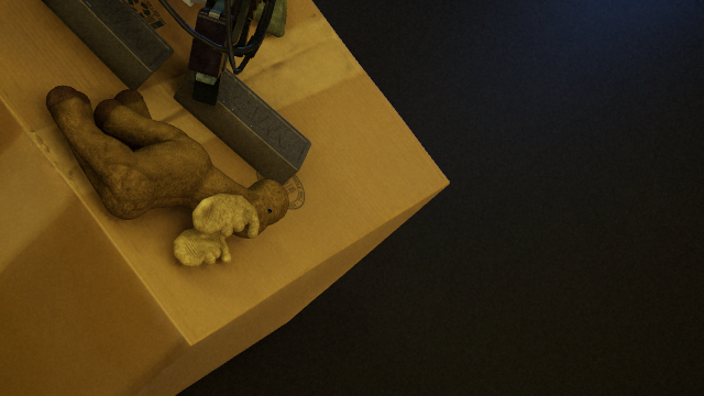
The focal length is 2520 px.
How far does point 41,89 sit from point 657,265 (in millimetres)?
1204

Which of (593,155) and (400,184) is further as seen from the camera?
(593,155)

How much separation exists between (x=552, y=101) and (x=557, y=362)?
1.461ft

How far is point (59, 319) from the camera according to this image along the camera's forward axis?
208.6cm

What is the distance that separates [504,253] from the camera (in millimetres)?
2890

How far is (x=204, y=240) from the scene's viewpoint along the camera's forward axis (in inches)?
82.09

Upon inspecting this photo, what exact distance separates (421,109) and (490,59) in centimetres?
19.9

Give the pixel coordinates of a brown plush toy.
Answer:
(122, 172)

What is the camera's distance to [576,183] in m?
3.083

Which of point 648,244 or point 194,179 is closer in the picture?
point 194,179

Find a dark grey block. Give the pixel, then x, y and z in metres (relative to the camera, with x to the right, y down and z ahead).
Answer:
[118,37], at (-0.199, -0.136, 2.146)

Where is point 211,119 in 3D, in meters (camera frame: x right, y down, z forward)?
(-0.122, -0.069, 2.195)

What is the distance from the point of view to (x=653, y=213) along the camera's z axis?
3.162 metres

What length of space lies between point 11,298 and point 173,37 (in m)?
0.296

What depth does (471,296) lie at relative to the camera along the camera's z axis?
2798mm

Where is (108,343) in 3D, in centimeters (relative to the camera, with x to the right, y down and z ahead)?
(-20.0, 12.0, 206.7)

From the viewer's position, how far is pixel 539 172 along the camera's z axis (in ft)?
9.977

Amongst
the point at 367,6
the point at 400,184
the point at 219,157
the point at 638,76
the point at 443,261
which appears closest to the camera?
the point at 219,157

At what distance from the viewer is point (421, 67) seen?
3.003 m
